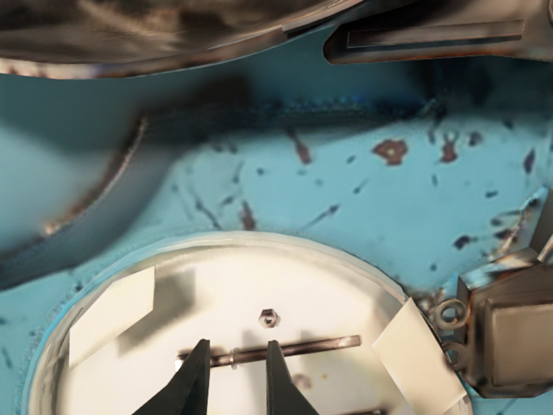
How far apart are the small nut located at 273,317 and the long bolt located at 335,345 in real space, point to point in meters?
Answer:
0.025
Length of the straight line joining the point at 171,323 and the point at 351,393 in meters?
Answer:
0.074
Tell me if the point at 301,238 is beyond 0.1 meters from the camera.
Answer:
yes
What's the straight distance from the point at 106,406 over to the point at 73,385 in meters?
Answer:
0.015
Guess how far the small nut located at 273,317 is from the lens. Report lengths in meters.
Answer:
0.179
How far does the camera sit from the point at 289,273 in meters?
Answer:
0.179
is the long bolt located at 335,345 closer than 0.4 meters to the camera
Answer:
yes
